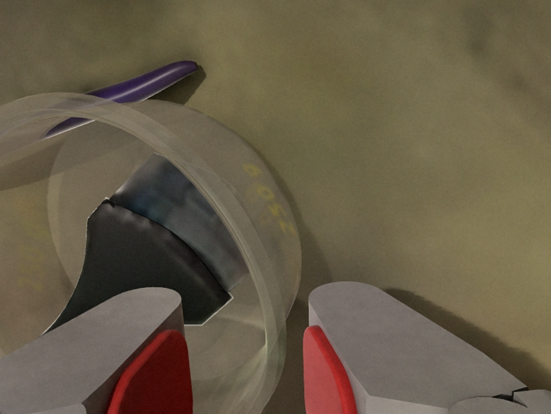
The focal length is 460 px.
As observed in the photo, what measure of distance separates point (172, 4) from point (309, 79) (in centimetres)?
5.2

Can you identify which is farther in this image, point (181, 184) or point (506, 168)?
point (181, 184)

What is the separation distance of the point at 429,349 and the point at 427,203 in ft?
0.24

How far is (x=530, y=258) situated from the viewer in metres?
0.13

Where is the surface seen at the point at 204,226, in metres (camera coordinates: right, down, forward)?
(-0.027, 0.007, 0.172)

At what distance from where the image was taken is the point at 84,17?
0.547 ft

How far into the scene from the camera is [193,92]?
17.3cm

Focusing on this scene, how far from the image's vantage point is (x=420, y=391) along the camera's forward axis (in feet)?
0.25

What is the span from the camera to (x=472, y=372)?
0.08 metres

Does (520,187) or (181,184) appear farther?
(181,184)

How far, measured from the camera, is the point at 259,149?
0.17m

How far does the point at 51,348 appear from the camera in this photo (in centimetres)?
9.4

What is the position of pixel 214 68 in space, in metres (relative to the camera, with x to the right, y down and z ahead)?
(-0.022, -0.050, 0.165)

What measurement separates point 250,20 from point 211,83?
30 millimetres

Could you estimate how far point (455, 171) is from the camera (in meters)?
0.14

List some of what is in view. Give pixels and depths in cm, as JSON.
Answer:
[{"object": "purple toothbrush", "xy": [126, 94], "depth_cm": 16.1}]

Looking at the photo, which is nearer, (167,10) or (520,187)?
(520,187)
